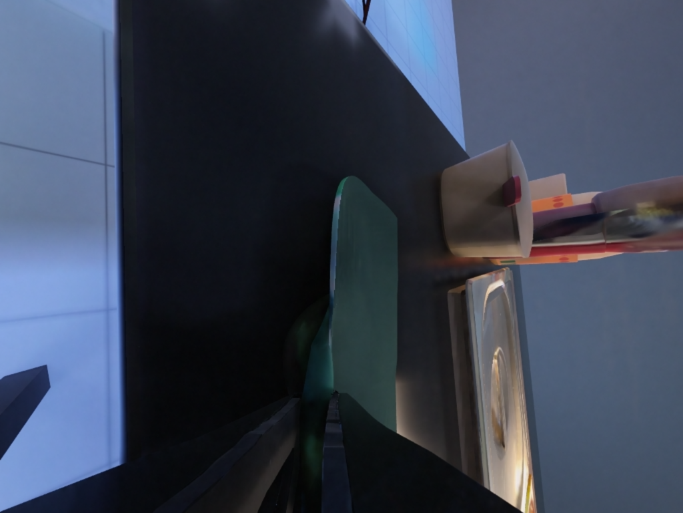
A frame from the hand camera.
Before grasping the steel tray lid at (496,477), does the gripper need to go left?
nope
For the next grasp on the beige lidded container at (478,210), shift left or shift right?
right
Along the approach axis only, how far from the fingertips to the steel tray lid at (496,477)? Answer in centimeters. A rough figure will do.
17 cm
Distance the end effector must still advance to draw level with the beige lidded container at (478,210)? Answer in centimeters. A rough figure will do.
12 cm
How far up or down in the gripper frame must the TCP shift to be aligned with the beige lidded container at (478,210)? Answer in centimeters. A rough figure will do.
9 cm up
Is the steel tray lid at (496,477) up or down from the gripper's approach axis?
down
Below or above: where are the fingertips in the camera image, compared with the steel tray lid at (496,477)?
above
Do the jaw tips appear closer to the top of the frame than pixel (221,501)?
yep
